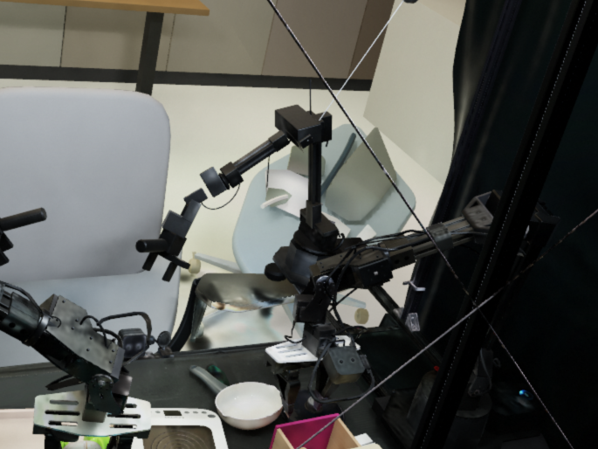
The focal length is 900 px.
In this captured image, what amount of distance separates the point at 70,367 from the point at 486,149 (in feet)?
3.01

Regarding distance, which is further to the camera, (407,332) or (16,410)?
(407,332)

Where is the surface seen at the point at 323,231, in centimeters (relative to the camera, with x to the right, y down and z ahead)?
(5.0, 1.3, 187.3)

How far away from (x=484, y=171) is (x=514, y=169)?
3.220 feet

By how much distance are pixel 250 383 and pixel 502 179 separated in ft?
1.89

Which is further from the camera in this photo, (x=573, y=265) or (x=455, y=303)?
(x=455, y=303)

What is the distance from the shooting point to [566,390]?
1559 mm

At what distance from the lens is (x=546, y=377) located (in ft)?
5.30

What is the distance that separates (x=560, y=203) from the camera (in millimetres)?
1563

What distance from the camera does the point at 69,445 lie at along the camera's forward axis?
4.015ft

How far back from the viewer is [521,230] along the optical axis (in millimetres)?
720

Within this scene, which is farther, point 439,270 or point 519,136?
point 439,270

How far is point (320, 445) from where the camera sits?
1.47 m

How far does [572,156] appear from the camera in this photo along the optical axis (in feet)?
4.93

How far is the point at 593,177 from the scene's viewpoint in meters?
1.48

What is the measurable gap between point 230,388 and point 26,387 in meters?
0.34

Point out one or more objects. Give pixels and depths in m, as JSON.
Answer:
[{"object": "white pan", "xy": [252, 405], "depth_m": 1.561}]

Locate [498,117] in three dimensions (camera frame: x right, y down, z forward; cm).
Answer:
(35.7, -19.2, 163.4)
